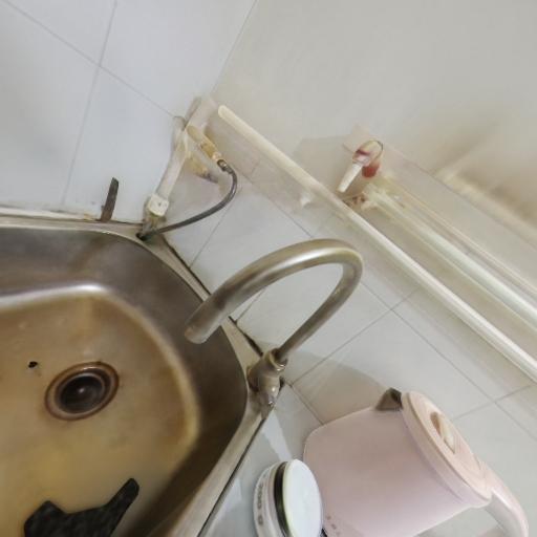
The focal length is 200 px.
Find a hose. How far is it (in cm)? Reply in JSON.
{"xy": [232, 192], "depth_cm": 40.9}
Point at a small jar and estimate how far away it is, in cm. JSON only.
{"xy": [262, 521], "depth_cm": 24.3}
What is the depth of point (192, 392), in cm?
50.2
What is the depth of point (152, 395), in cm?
46.4
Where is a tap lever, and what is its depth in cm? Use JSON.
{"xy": [269, 400], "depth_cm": 36.2}
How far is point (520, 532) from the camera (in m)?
0.233
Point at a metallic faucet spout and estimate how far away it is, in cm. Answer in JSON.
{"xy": [249, 282], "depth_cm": 15.0}
